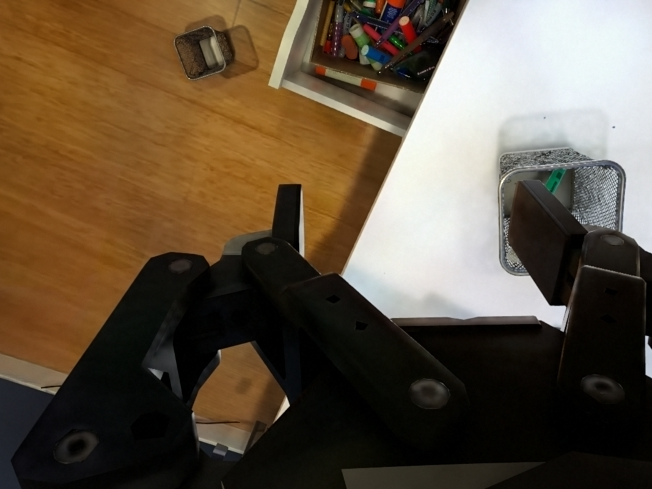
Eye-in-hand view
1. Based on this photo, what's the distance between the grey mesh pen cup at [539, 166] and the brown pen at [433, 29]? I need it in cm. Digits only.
44.4
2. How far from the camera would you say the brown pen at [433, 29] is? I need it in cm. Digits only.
78.9
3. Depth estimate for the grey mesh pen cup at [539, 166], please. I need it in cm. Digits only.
42.7
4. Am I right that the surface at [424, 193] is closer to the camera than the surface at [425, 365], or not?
No.
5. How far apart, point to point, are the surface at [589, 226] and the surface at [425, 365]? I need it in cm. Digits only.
8.4
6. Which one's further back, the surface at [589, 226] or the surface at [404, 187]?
surface at [404, 187]
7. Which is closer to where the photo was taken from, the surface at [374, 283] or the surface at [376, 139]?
surface at [374, 283]
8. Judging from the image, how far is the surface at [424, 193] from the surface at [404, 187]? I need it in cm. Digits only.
2.2
